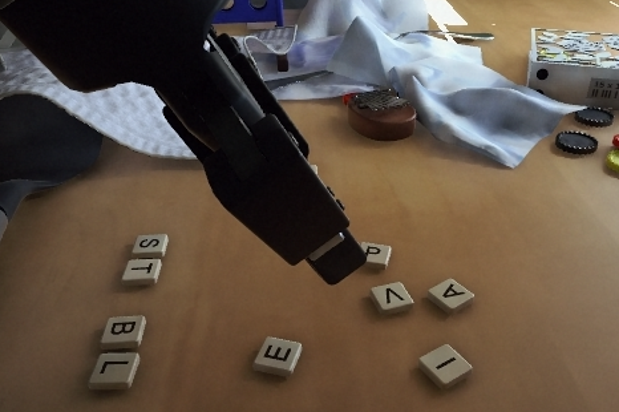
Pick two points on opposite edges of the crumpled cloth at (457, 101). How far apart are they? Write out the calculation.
True span ≈ 15.6 cm
Edges: (389, 74), (545, 136)
Span in pixels = sqrt((545 - 389)^2 + (136 - 74)^2) = 168 px
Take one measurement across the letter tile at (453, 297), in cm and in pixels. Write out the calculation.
True span ≈ 1.9 cm
Edges: (437, 285), (464, 306)
Span in pixels = sqrt((464 - 437)^2 + (306 - 285)^2) = 34 px
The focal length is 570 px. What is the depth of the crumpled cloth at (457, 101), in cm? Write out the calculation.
Depth = focal length * true span / span in pixels = 570 * 15.6 / 168 = 52.9 cm
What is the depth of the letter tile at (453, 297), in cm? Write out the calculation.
Depth = focal length * true span / span in pixels = 570 * 1.9 / 34 = 31.9 cm
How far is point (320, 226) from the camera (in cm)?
19.5
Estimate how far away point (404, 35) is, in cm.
67.4
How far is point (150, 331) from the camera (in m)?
0.292
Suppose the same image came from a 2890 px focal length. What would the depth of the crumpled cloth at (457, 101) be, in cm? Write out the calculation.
Depth = focal length * true span / span in pixels = 2890 * 15.6 / 168 = 268.4 cm
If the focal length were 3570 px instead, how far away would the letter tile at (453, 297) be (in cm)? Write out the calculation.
Depth = focal length * true span / span in pixels = 3570 * 1.9 / 34 = 199.5 cm
